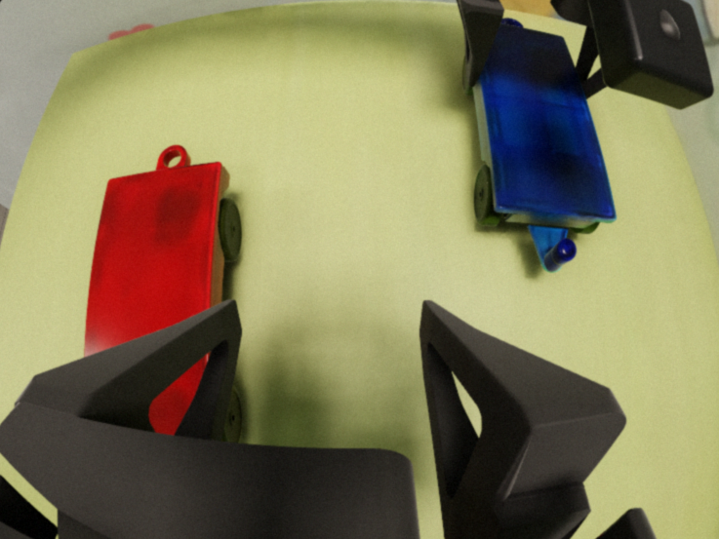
**Question:** what is distance of pixel (219, 273) to the camera
I need it in inches. Answer in a sentence.
**Answer:** It's roughly 7.2 inches from the lens.

**Question:** Farther one, pixel (640, 127) or the blue toy carriage near (542, 122)? Answer in a sentence.
**Answer:** My answer is pixel (640, 127).

**Question:** Camera distance of pixel (360, 519)? I need it in inches. Answer in a sentence.
**Answer:** It's 1.4 inches away.

**Question:** Can you tell how far pixel (654, 442) is from the camera? I need it in inches. Tell me briefly.
**Answer:** 7.1 inches.

**Question:** camera to pixel (645, 1) distance pls
I need it in inches. Tell me briefly.
**Answer:** Around 3.1 inches.

